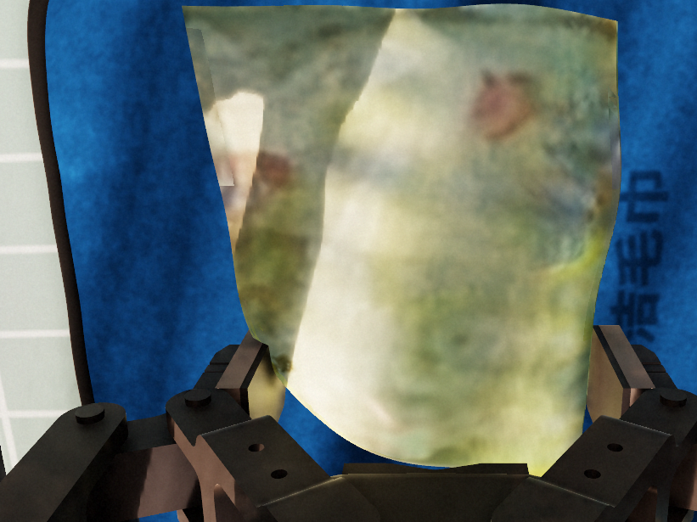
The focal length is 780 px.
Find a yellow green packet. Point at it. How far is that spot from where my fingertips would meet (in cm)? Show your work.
Where the fingertips would meet: at (435, 356), depth ≈ 19.7 cm
Yellow green packet: at (392, 238), depth ≈ 16.0 cm
Ahead = object depth - fingertip depth = 16.0 - 19.7 = -3.7 cm
Right of the fingertips ≈ -0.9 cm
Down from the fingertips ≈ -2.9 cm
Total distance = √(ahead² + right² + down²) = √((-3.7)² + (-0.9)² + (-2.9)²) = 4.8 cm
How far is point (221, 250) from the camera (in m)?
0.324
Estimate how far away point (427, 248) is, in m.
0.160
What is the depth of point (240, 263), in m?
0.171
